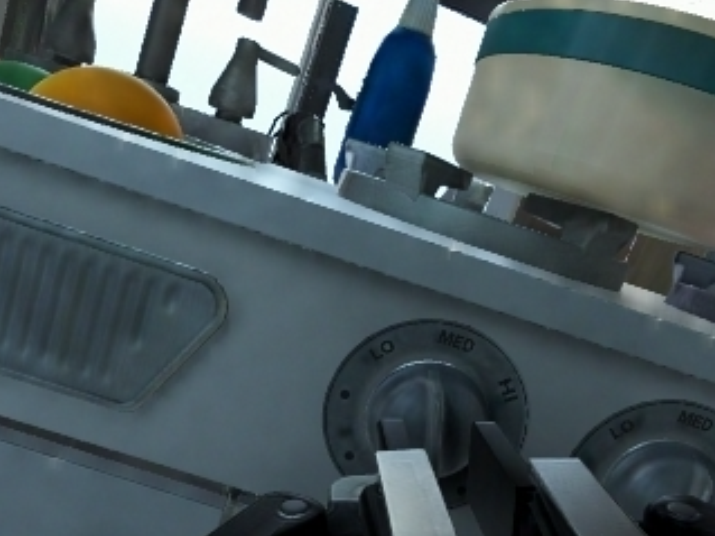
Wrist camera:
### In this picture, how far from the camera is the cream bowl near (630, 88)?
about 21.5 cm

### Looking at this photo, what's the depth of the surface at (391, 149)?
about 25.0 cm

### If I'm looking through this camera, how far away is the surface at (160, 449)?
about 18.8 cm

